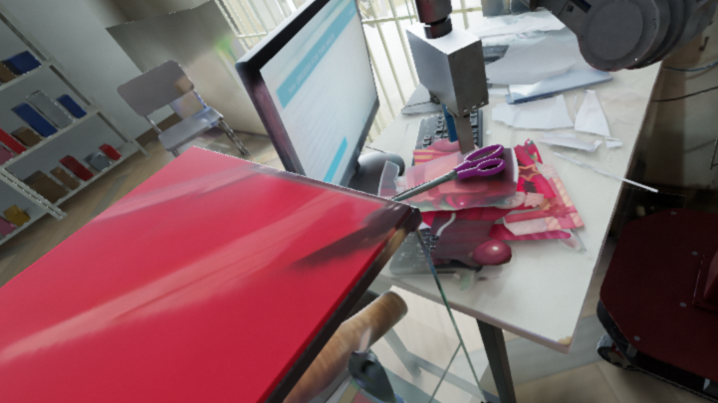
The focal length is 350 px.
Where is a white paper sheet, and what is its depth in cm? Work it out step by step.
Pixel: (546, 60)
Opposite edges: (491, 83), (567, 49)
Size in the image = √((567 - 491)² + (83 - 49)²) = 83 px
Actual size ≈ 19.5 cm
Depth = focal length · actual size / size in the image = 350 · 19.5 / 83 = 82.2 cm
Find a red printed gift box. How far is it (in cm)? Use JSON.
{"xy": [505, 183], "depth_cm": 60.7}
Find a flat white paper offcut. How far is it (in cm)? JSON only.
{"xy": [546, 110], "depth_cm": 75.0}
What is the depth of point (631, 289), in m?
0.964
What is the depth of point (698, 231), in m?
1.019
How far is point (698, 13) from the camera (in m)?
0.281
